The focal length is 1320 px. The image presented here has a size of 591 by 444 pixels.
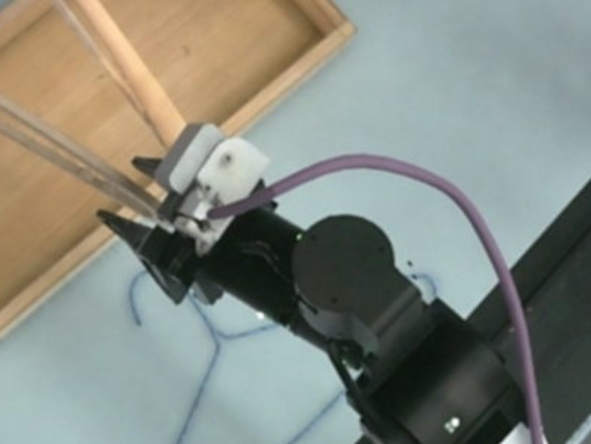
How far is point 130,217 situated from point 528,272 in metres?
0.425

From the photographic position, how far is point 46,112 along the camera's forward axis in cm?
132.5

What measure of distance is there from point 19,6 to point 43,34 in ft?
0.177

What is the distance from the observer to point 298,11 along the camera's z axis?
1.378 meters

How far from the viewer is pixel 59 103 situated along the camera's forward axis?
1.328 m

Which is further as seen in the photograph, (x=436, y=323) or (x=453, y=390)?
(x=436, y=323)

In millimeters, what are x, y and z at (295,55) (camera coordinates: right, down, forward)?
(0, -172, 1370)

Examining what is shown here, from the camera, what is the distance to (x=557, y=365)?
1.362 meters

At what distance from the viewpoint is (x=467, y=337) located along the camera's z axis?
760mm

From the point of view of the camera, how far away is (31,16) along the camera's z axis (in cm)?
131.8

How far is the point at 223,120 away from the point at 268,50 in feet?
0.288

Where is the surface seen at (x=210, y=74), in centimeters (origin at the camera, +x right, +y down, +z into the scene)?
(-8.7, -15.0, 135.4)

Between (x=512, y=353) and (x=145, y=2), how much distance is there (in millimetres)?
519

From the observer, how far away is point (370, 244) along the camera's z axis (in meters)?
0.713

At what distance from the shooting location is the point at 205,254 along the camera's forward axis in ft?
2.555
